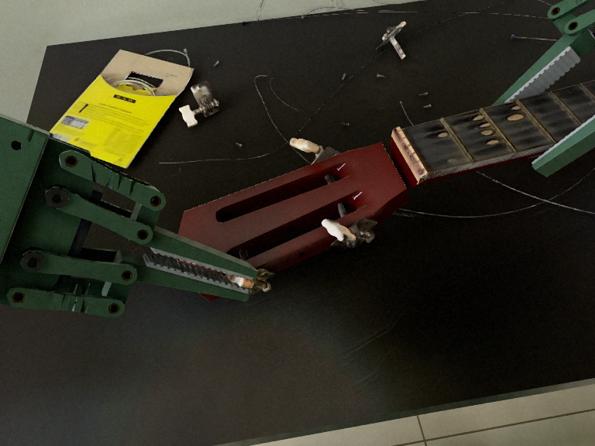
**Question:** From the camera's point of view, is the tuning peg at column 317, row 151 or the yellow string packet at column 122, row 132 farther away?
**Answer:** That would be the yellow string packet.

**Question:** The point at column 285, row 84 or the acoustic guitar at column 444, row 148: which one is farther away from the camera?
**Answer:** Looks like the point at column 285, row 84.

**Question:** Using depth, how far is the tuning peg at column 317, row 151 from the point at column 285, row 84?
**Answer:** I'd say 210 mm.

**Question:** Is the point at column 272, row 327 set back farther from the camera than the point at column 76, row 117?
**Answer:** no

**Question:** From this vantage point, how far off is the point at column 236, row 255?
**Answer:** 331 mm.

